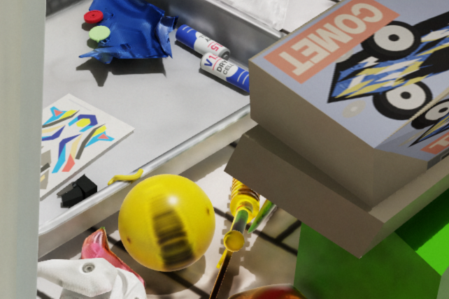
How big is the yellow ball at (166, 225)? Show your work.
Physical size: about 6.2 cm
Opposite edges: (166, 174), (166, 271)
Size in pixels = 271 - 174 = 97 px
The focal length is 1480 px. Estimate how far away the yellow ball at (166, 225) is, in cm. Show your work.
Distance from the camera = focal length * physical size / size in pixels = 1480 * 6.2 / 97 = 94.6 cm
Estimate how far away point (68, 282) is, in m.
0.882
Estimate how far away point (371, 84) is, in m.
0.808
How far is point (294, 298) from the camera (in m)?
0.915
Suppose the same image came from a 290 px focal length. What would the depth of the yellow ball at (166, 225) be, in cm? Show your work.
Distance from the camera = focal length * physical size / size in pixels = 290 * 6.2 / 97 = 18.5 cm
